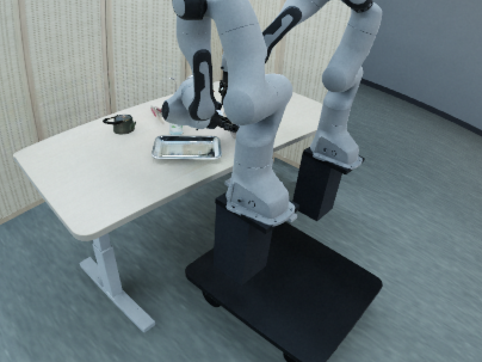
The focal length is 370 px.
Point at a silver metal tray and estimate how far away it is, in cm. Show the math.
Location: (173, 146)
Edges: (152, 147), (220, 147)
Span in the image = 220 - 152 = 68 px
Actual span ≈ 26.2 cm
Depth = focal length · actual span / span in the image = 370 · 26.2 / 68 = 142.6 cm
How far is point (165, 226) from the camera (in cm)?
208.4
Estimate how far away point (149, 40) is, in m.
1.913
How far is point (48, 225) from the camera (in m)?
1.974
